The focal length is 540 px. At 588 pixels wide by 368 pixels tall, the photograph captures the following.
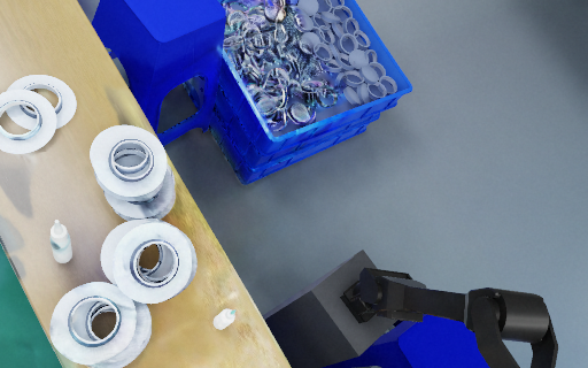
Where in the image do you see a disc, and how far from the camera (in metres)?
(146, 211), 0.863 metres

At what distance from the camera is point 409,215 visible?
1.92 metres

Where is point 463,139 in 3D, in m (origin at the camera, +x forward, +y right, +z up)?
(2.167, 0.677, 0.177)

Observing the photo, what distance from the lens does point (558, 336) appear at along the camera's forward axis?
1933mm

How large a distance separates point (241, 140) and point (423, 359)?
0.80m

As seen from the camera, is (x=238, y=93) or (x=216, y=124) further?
(x=216, y=124)

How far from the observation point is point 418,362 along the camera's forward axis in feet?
4.04

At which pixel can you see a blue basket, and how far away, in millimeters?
(229,146), 1714 millimeters

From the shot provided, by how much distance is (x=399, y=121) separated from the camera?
2.08 meters

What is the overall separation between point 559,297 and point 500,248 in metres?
0.29

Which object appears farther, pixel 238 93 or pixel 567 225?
pixel 567 225

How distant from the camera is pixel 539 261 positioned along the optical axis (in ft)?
6.71

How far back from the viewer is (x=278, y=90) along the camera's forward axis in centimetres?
159.1

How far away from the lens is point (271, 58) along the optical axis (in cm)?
166.2

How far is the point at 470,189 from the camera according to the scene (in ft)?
6.79

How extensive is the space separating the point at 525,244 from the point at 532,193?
0.790 ft

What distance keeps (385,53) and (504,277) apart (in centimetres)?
91.1

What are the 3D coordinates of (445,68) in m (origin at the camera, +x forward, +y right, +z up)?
(2.302, 0.641, 0.490)

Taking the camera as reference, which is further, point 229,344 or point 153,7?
point 153,7
